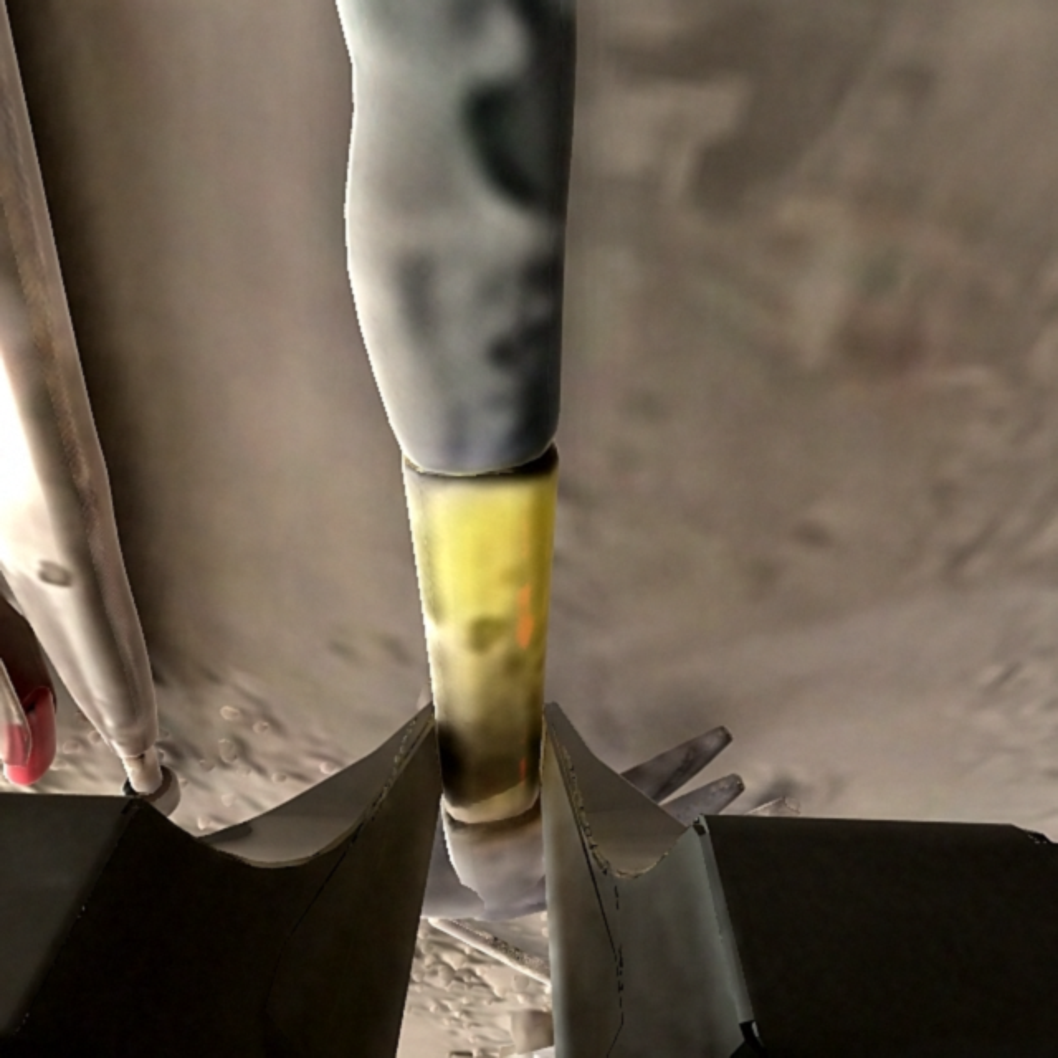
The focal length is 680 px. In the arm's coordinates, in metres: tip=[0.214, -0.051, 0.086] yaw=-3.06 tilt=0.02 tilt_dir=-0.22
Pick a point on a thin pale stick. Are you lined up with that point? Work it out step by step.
Thin pale stick: pixel (478, 938)
Spot straight below the gripper: (498, 642)
Gap right in the picture ≈ -0.007 m
Gap up in the picture ≈ -0.157 m
Picture right, in the arm's axes = (cos(yaw), sin(yaw)) = (cos(-3.06), sin(-3.06)) = (-0.997, -0.082)
Picture up, in the arm's axes = (-sin(yaw), cos(yaw)) = (0.082, -0.997)
Move = gap right * picture right + gap up * picture up = -0.007 * (-0.997, -0.082) + (-0.157) * (0.082, -0.997) = (-0.006, 0.157) m
Goal = tip + move = (0.214, -0.051) + (-0.006, 0.157) = (0.208, 0.106) m
Length of the move = sqrt((-0.006)^2 + 0.157^2) = 0.157 m
Lined up (within 0.02 m)? 0.157 >= 0.02, so no
